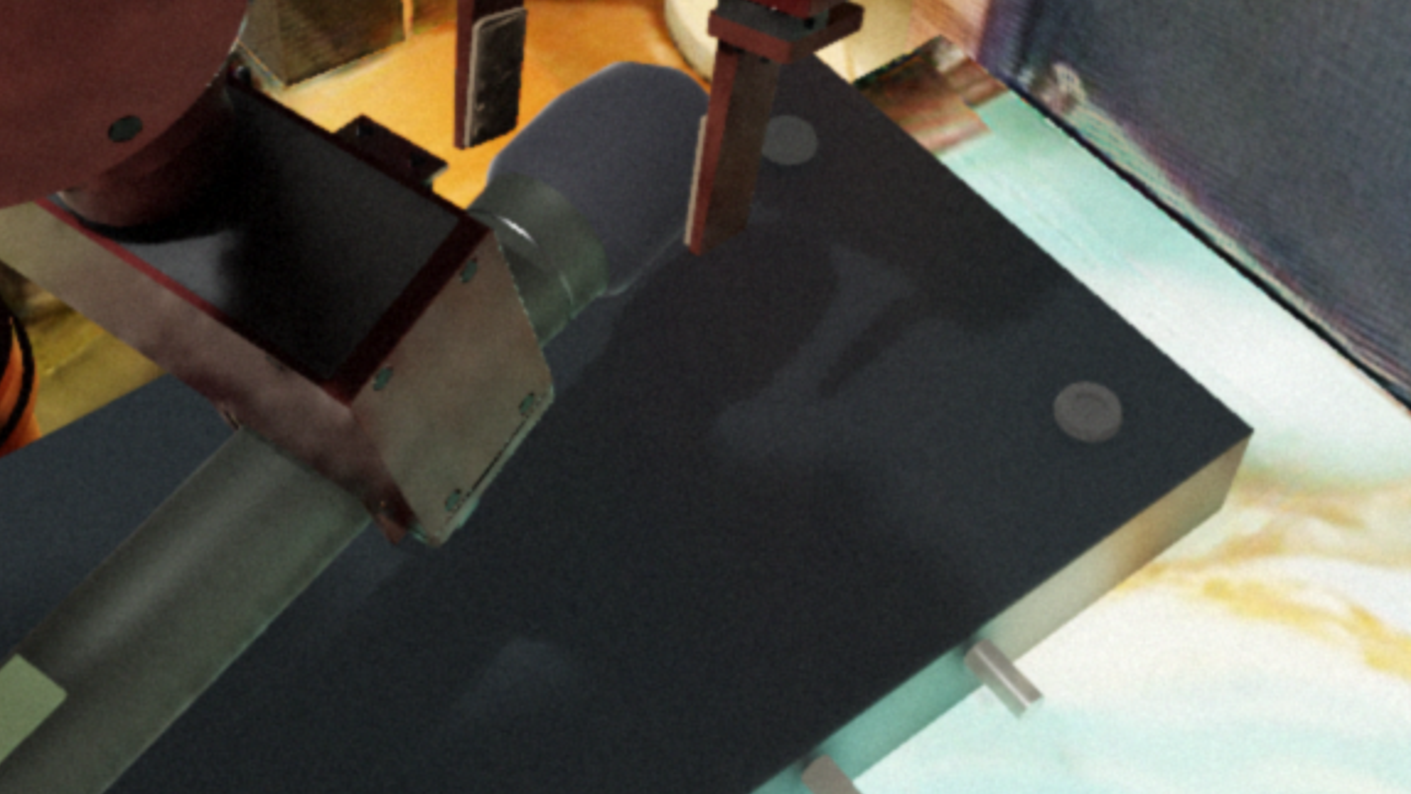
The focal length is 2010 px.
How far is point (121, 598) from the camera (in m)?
0.459
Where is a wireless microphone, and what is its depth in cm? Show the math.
Location: (92, 731)
Edges: (5, 656), (122, 772)
Span in the image = √((122 - 5)² + (772 - 656)²) = 165 px
Physical span ≈ 3.7 cm
Distance from the camera = focal length × physical span / span in the image = 2010 × 3.7 / 165 = 45.1 cm
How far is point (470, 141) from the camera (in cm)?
58.5
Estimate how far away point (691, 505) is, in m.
0.611
